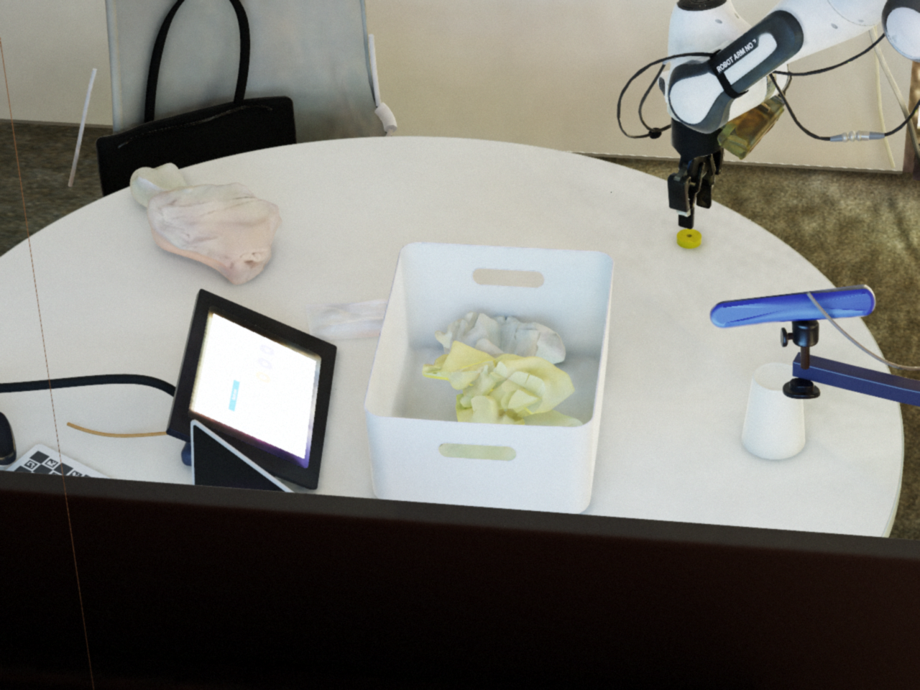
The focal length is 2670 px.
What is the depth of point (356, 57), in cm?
436.3
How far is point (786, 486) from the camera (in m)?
3.43
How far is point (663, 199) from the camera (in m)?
3.96
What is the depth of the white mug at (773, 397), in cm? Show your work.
Physical size ~ 12.6 cm
Edge pixels: (773, 362), (773, 459)
Apparent size = 459 - 362 = 97 px
Distance from the camera = focal length * physical size / apparent size = 2670 * 12.6 / 97 = 346.8 cm
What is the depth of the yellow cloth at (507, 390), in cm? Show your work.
Physical size ~ 18.7 cm
Edge pixels: (422, 374), (562, 401)
Apparent size = sqrt((562 - 422)**2 + (401 - 374)**2) = 143 px
Distance from the camera = focal length * physical size / apparent size = 2670 * 18.7 / 143 = 349.2 cm
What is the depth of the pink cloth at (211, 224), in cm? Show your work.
Physical size ~ 12.3 cm
Edge pixels: (194, 259), (232, 183)
Apparent size = sqrt((232 - 194)**2 + (259 - 183)**2) = 85 px
Distance from the camera = focal length * physical size / apparent size = 2670 * 12.3 / 85 = 386.4 cm
